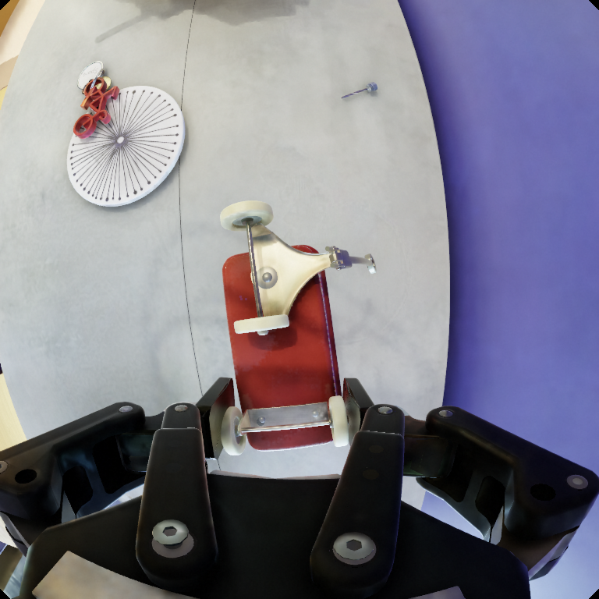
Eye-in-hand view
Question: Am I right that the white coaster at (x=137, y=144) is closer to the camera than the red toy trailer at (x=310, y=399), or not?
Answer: no

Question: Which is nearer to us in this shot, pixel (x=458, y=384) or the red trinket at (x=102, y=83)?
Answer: the red trinket at (x=102, y=83)

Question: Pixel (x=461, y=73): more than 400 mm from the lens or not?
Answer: no

